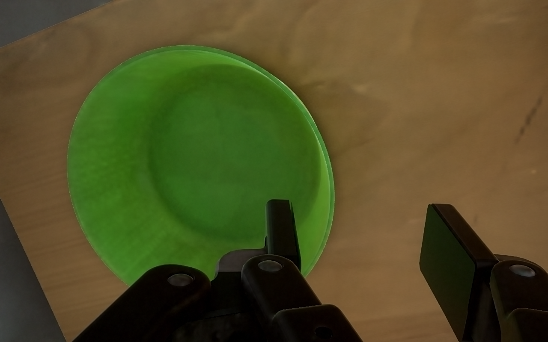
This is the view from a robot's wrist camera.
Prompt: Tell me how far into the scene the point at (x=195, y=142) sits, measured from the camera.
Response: about 28.7cm

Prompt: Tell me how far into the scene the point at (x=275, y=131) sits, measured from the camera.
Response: about 27.6cm

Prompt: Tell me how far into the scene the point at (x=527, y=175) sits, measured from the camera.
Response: about 25.6cm

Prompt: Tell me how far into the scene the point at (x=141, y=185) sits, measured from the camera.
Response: about 29.5cm

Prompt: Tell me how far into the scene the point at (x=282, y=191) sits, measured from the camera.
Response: about 28.4cm

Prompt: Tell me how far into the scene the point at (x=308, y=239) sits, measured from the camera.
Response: about 26.0cm

